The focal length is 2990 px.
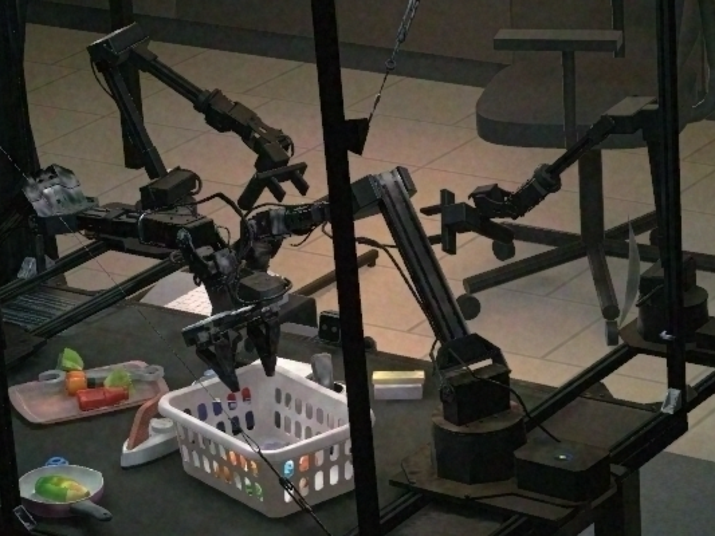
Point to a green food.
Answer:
[121, 377]

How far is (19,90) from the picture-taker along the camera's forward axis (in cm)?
475.6

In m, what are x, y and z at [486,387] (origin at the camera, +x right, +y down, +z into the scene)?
(0.172, 0.161, 4.004)

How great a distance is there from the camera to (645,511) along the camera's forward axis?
5.67 m

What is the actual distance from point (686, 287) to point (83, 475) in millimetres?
954

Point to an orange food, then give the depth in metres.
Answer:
[79, 377], 4.409 metres

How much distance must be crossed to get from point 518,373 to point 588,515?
87.60 inches

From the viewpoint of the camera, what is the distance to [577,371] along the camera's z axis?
20.743ft

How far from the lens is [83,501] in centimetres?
402.3

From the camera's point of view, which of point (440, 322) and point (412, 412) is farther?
point (412, 412)

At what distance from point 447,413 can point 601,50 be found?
2297 mm

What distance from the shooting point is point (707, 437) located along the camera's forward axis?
5.97 m

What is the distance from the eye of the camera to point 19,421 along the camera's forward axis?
14.308 feet

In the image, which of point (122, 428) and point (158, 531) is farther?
point (122, 428)

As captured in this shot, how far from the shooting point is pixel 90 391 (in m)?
4.37

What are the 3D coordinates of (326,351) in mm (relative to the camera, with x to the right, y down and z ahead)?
(-47, 127, 4533)

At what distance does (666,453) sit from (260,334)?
1938mm

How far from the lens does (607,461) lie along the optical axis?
12.967 feet

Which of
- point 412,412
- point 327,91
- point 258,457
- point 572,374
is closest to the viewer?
point 327,91
